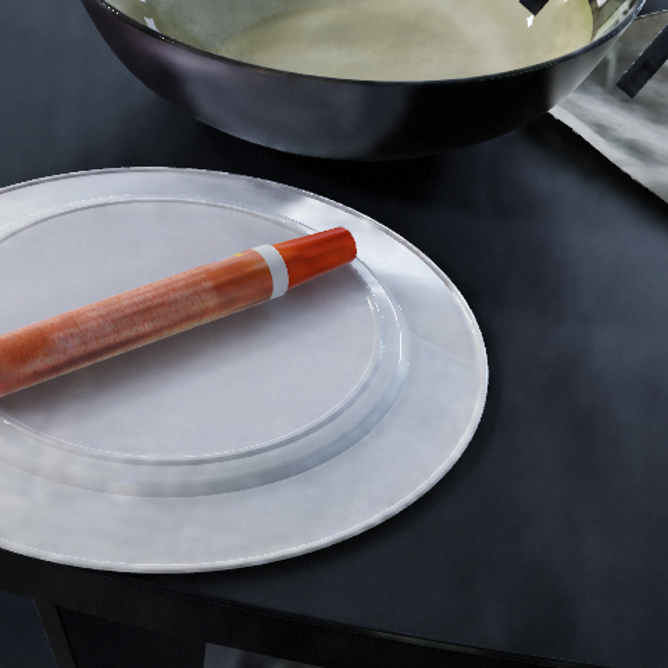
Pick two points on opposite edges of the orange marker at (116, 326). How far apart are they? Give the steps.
Physical size ≈ 1.6 cm
Opposite edges: (107, 298), (125, 351)
Apparent size = sqrt((125 - 107)^2 + (351 - 298)^2) = 56 px
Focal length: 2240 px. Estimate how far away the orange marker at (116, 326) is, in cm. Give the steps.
Distance = focal length * physical size / apparent size = 2240 * 1.6 / 56 = 64.0 cm
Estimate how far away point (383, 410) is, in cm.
63.2
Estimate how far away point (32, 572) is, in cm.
58.6
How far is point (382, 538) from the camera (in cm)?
60.1
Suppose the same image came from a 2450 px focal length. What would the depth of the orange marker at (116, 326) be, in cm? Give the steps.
Distance = focal length * physical size / apparent size = 2450 * 1.6 / 56 = 70.0 cm
